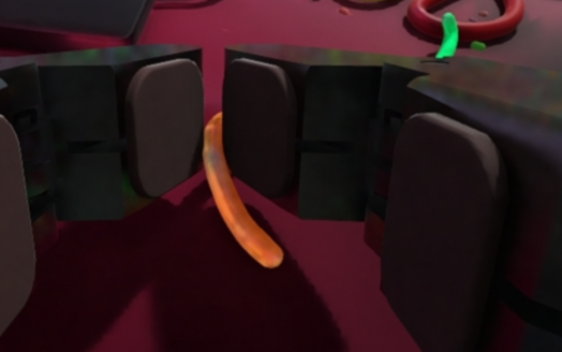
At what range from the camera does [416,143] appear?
0.067m

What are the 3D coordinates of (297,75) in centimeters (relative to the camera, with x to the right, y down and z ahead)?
(0.3, -2.0, 10.1)

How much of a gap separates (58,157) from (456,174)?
75mm

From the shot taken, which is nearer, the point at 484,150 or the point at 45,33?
the point at 484,150

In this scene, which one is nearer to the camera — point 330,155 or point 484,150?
point 484,150

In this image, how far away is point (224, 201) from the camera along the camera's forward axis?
0.128 metres

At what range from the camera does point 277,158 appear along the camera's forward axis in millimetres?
107

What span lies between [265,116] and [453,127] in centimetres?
5.5

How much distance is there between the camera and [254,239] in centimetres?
12.6

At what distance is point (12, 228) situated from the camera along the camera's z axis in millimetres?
65

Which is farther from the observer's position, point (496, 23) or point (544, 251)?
point (496, 23)

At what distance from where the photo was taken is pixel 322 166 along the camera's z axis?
4.13 inches

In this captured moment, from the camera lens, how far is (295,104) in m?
0.102

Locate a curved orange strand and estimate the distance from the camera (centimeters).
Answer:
(215, 175), 12.9 centimeters

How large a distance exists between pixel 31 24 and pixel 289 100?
141mm

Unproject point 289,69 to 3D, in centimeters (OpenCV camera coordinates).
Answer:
(0.1, -2.2, 10.3)

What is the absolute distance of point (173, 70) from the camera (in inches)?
4.29

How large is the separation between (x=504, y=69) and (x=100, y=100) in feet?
0.236
